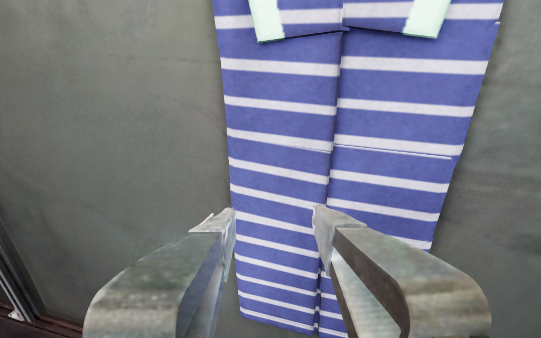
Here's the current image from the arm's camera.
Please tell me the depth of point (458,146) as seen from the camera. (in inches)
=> Around 8.2 inches.
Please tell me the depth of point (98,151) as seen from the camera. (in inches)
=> Around 12.3 inches.
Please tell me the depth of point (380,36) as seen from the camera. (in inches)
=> Around 7.5 inches.
